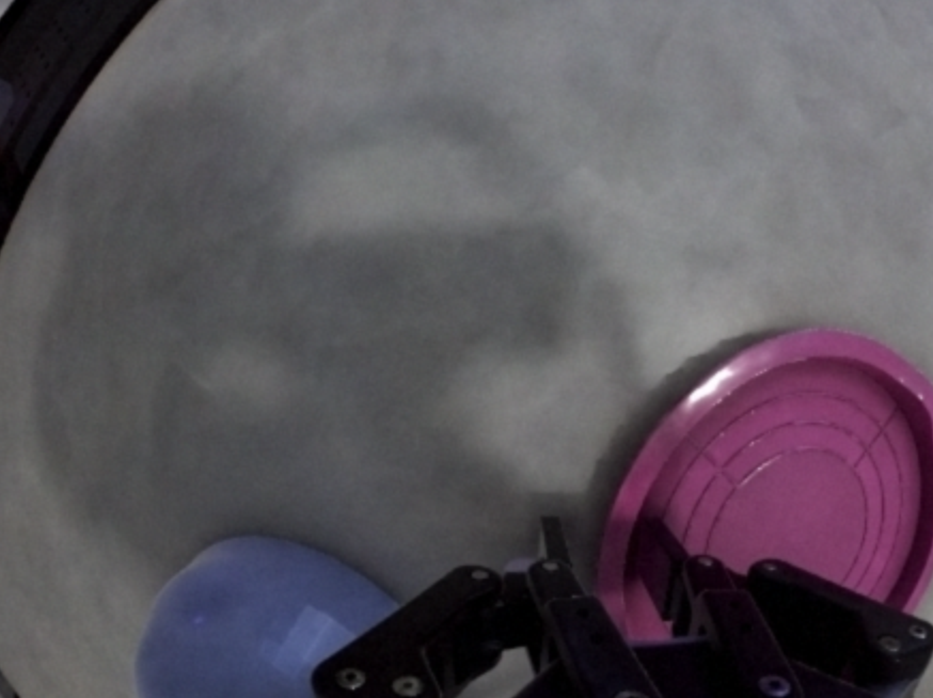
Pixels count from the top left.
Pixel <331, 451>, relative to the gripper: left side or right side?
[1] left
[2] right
1
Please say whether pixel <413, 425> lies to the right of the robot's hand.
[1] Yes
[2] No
2
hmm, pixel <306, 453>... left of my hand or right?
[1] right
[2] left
2
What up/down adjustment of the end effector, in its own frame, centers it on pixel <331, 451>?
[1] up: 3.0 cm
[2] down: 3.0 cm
1
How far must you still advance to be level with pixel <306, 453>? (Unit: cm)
1.1 cm.
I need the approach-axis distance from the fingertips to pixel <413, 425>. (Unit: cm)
1.0 cm.
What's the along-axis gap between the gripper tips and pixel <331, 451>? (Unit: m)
0.011 m.
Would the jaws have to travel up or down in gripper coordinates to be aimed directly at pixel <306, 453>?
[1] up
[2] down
1
